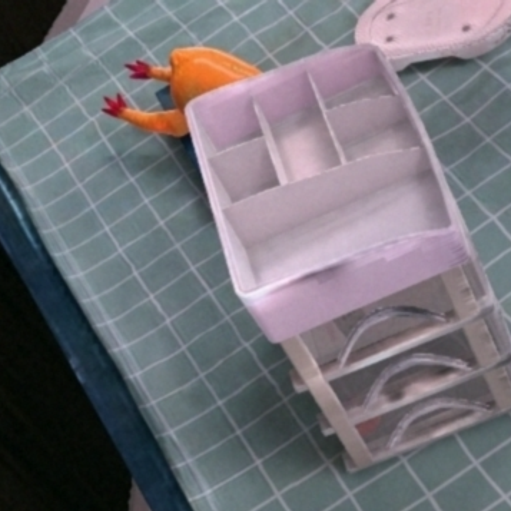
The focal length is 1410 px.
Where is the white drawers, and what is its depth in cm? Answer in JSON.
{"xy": [331, 152], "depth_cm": 106.4}
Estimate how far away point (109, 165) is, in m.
1.45
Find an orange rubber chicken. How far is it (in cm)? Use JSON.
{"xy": [206, 72], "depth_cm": 133.0}
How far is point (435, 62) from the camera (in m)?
1.35
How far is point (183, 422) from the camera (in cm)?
121.6
